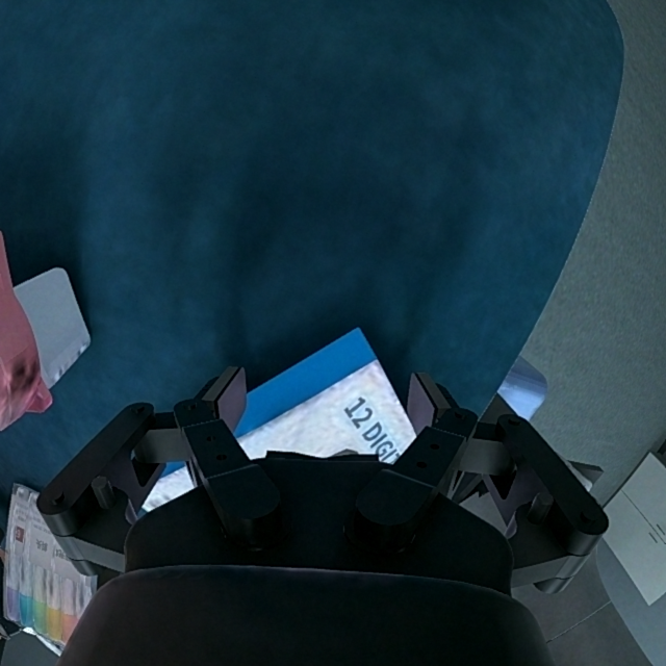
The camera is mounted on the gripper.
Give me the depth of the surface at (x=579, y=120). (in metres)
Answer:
The depth is 0.123 metres.
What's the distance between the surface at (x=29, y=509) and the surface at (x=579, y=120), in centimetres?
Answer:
I get 48.0 centimetres.
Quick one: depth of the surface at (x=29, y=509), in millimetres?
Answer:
162 millimetres.
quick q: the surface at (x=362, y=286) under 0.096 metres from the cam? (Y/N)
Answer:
N.
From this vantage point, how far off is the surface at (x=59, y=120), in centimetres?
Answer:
Looks like 9.3 centimetres.
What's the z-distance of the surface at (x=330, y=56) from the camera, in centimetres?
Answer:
Depth: 10.5 centimetres.
